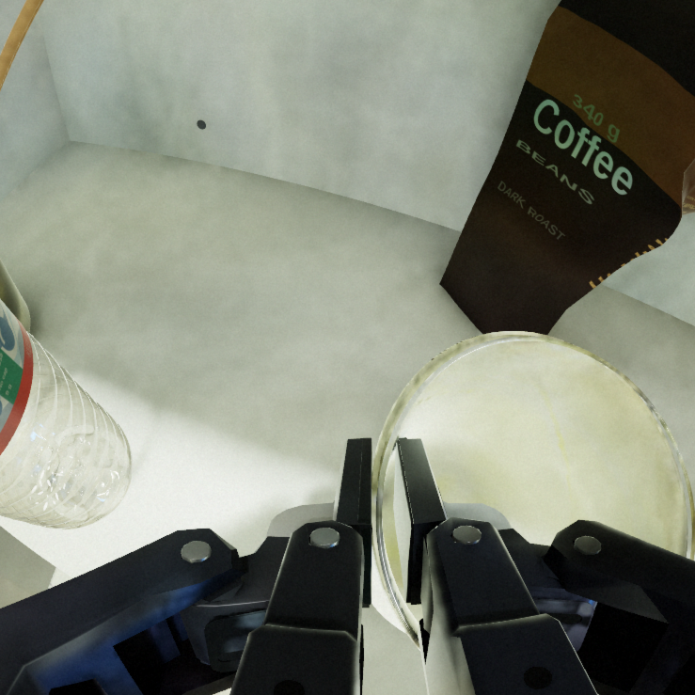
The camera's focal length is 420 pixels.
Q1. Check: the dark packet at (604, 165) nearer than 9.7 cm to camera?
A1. No

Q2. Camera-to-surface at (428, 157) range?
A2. 23.7 cm

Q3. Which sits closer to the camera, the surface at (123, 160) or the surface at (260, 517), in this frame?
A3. The surface at (260, 517)

